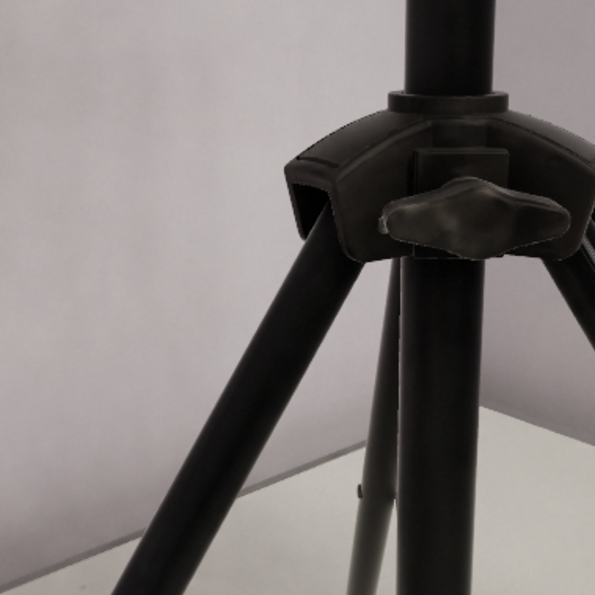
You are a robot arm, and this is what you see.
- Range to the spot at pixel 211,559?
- 56.4 cm.
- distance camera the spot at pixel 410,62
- 20.1 cm.
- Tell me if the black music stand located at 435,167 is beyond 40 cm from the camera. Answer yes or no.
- No.
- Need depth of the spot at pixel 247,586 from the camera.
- 53.6 cm.
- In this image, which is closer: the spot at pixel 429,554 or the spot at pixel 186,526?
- The spot at pixel 186,526.
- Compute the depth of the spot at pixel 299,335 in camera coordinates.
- 19.5 cm.
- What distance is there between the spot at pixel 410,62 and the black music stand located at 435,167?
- 2.6 cm.
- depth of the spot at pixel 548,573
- 54.1 cm.
